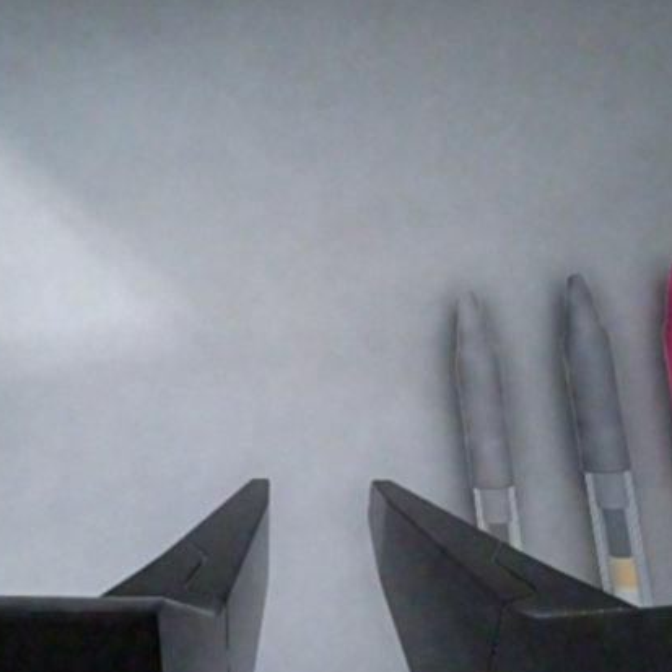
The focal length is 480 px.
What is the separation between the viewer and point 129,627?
0.091 feet

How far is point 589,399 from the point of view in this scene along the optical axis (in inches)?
5.73

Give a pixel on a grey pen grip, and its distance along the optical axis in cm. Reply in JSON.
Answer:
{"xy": [604, 418], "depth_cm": 14.3}

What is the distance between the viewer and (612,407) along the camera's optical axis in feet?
0.47

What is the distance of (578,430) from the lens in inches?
5.83

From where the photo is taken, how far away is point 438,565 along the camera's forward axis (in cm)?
6.8

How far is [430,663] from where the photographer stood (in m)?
0.07

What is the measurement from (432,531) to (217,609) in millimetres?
39

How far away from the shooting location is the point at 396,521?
0.275 feet

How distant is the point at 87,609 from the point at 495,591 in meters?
0.05

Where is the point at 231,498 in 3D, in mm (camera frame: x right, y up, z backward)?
(-20, -32, -84)

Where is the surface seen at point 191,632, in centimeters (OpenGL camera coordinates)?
(-1.3, -2.6, -3.6)

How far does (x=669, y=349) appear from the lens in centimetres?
15.6
